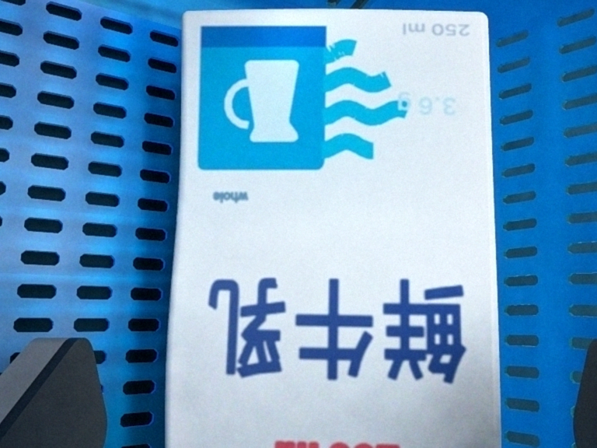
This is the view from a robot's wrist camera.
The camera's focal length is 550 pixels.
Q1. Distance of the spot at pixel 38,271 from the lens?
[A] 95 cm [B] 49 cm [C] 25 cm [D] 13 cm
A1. [D] 13 cm

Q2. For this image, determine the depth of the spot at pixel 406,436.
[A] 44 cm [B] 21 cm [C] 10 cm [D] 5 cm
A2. [C] 10 cm

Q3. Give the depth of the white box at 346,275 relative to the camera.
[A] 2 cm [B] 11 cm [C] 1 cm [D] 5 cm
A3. [B] 11 cm

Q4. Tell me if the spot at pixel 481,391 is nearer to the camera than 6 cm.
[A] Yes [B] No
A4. [B] No

